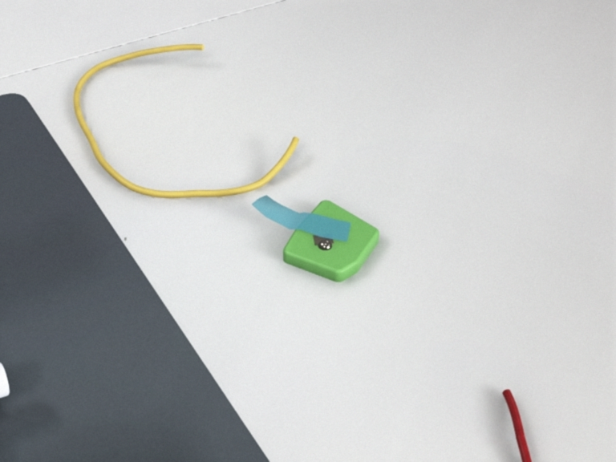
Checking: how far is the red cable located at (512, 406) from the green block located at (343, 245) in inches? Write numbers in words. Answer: Five inches.
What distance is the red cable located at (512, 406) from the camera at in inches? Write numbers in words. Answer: Fifteen inches.
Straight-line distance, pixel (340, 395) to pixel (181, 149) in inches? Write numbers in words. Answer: Eight inches.
